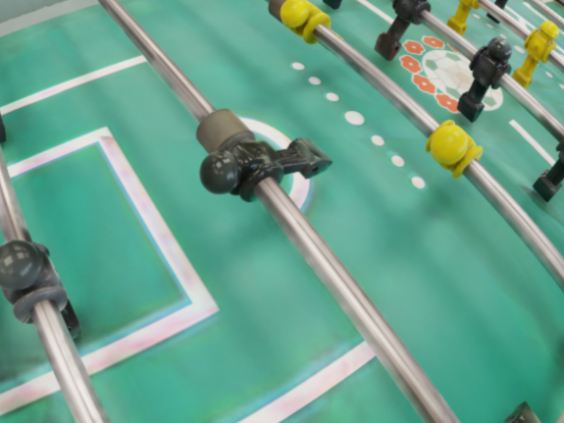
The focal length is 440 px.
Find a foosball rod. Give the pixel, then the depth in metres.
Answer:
(43, 301), 0.195 metres

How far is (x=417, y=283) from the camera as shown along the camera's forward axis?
1.112 ft

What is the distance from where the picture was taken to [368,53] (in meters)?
0.511

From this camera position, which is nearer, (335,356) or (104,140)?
(335,356)

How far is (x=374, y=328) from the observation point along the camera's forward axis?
0.223 m

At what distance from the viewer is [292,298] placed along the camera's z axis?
0.313 m

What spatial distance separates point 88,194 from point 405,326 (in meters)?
0.270

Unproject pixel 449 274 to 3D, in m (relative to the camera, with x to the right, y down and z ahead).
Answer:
(0.142, 0.052, 0.349)

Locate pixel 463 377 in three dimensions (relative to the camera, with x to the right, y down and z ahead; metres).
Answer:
(0.141, 0.123, 0.299)

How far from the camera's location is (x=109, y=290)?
0.952 ft

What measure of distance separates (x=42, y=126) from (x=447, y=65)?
0.489 metres

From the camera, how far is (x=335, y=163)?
1.297 ft

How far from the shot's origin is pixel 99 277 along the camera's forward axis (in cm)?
29.4

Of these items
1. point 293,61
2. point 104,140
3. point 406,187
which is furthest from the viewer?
point 293,61

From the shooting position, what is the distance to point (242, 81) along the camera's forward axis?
17.32 inches

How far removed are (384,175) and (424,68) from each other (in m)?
0.206

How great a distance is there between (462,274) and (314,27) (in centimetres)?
25.1

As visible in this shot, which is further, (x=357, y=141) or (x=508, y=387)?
(x=357, y=141)
